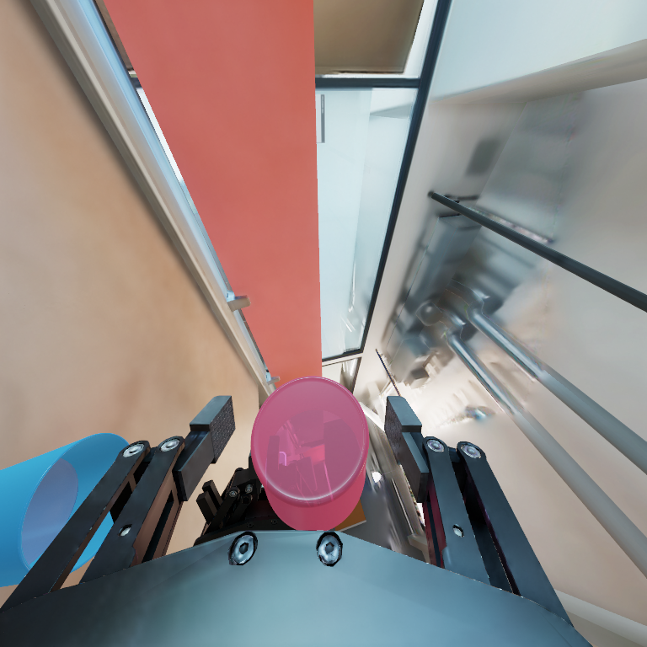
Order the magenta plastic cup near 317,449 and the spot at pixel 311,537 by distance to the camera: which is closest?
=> The nearer one is the spot at pixel 311,537.
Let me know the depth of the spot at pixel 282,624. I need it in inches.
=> The spot at pixel 282,624 sits about 1.1 inches away.
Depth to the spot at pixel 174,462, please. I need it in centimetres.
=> Close to 6.0 centimetres.
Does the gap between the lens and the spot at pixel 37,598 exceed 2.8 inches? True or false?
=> false
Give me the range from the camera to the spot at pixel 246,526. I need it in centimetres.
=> 13.5 centimetres, roughly.
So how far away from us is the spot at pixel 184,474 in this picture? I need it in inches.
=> Its depth is about 2.4 inches.
